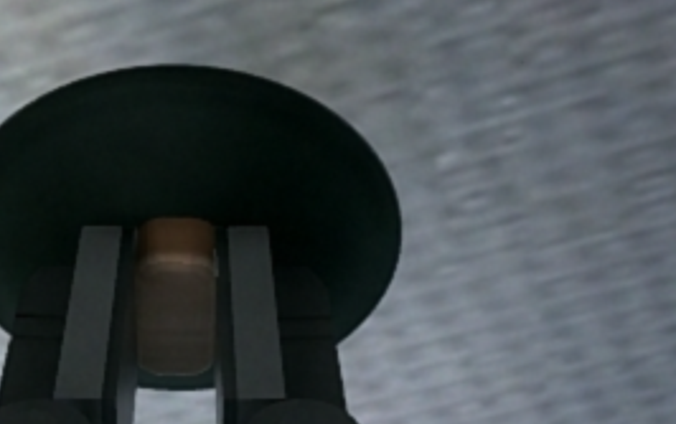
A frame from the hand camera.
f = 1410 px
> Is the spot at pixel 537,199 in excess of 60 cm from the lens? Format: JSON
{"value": false}
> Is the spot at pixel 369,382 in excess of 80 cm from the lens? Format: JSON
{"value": false}
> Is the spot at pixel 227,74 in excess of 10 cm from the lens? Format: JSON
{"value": true}
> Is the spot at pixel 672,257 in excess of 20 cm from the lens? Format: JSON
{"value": true}
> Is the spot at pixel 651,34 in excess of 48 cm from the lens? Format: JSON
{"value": false}
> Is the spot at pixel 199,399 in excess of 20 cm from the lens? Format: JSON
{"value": true}
